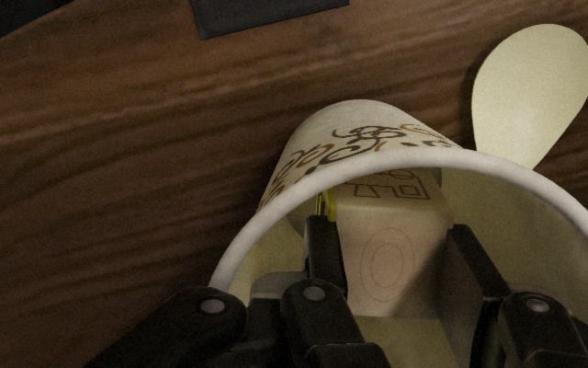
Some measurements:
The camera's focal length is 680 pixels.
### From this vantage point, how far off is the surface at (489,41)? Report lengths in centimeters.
22.8 centimeters.

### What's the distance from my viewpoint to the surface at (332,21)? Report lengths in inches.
8.9 inches.

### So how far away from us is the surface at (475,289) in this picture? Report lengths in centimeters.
13.9 centimeters.

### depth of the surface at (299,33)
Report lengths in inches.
8.9 inches.

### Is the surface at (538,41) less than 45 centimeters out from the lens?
Yep.

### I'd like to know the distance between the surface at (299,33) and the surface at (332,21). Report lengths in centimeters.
1.2 centimeters.

